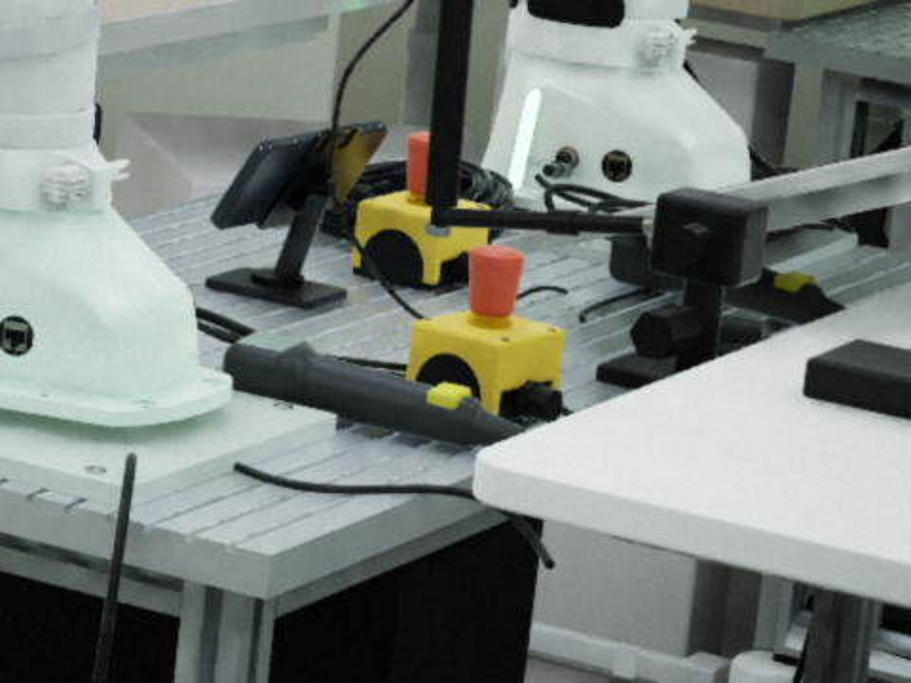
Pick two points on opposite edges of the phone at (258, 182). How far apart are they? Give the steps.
Physical size ≈ 7.7 cm
Edges: (226, 229), (291, 134)
Apparent size = √((291 − 226)² + (229 − 134)²) = 115 px
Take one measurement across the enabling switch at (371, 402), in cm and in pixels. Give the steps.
Physical size ≈ 3.4 cm
Edges: (365, 426), (380, 371)
Apparent size = √((380 − 365)² + (426 − 371)²) = 57 px
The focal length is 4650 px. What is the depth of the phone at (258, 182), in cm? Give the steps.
Distance = focal length × physical size / apparent size = 4650 × 7.7 / 115 = 311.3 cm
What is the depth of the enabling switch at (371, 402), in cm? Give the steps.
Distance = focal length × physical size / apparent size = 4650 × 3.4 / 57 = 277.4 cm
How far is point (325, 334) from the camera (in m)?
3.023
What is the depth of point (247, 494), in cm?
261.3
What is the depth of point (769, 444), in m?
2.663
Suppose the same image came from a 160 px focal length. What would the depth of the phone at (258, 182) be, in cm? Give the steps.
Distance = focal length × physical size / apparent size = 160 × 7.7 / 115 = 10.7 cm
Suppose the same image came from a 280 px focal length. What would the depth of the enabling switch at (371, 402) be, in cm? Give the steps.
Distance = focal length × physical size / apparent size = 280 × 3.4 / 57 = 16.7 cm
